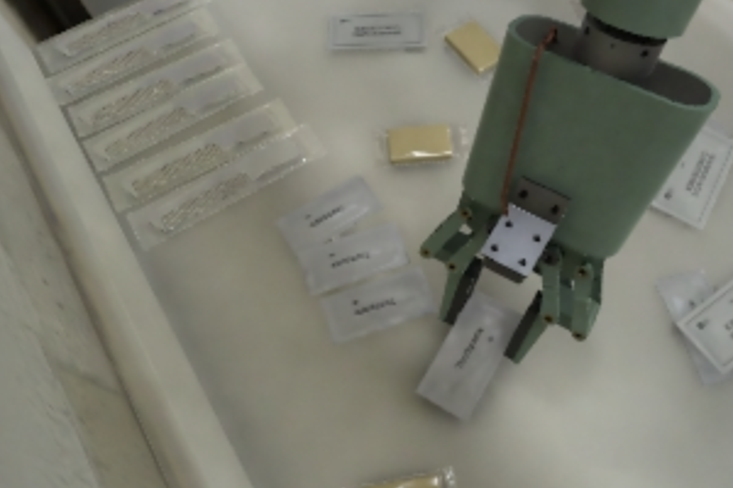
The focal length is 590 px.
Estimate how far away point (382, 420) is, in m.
0.412
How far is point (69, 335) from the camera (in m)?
0.293
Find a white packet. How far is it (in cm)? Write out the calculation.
Location: (460, 386)
Opposite edges: (440, 407), (500, 302)
Size in pixels = sqrt((500 - 440)^2 + (407 - 302)^2) = 121 px
Physical size: about 8.3 cm
Distance = focal length * physical size / size in pixels = 590 * 8.3 / 121 = 40.5 cm
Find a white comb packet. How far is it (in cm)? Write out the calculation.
Location: (194, 30)
Opposite edges: (54, 92), (212, 18)
Size in pixels = sqrt((212 - 54)^2 + (92 - 18)^2) = 174 px
Physical size: about 16.4 cm
Distance = focal length * physical size / size in pixels = 590 * 16.4 / 174 = 55.6 cm
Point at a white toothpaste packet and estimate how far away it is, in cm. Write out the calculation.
Location: (406, 301)
Opposite edges: (327, 322), (429, 288)
Size in pixels = sqrt((429 - 327)^2 + (322 - 288)^2) = 108 px
Physical size: about 8.2 cm
Distance = focal length * physical size / size in pixels = 590 * 8.2 / 108 = 44.8 cm
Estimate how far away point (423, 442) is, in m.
0.404
